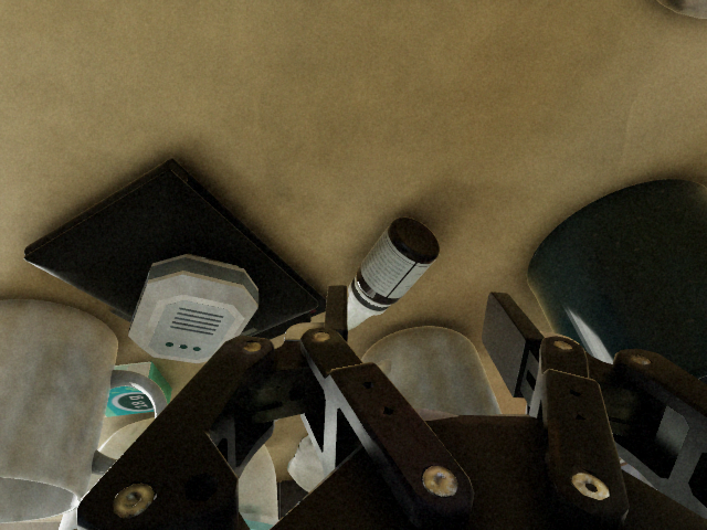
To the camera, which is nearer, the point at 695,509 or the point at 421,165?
the point at 695,509

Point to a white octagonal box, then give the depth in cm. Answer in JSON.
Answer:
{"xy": [199, 318], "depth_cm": 18.1}

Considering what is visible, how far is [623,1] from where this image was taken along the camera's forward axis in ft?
0.469

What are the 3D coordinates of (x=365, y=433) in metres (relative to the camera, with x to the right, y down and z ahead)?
(0.002, 0.032, 0.082)

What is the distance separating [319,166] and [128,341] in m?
0.163

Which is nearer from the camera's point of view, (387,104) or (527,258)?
(387,104)

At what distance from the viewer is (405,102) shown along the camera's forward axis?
0.526 ft

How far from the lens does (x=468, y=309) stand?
27.2cm

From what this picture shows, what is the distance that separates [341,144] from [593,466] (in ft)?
0.440

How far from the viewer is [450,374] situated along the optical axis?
24.8 centimetres

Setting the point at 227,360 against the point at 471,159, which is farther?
the point at 471,159

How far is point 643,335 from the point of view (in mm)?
174

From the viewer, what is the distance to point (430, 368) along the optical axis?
0.819ft

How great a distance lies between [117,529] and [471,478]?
0.058 meters

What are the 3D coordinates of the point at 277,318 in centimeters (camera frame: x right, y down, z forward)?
(-3.9, 2.8, 22.5)

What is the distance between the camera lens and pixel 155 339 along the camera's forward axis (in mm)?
189

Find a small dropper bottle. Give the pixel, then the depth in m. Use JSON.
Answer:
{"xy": [373, 275], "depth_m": 0.201}

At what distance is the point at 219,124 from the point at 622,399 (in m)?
0.154

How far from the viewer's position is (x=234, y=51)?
14.0 centimetres
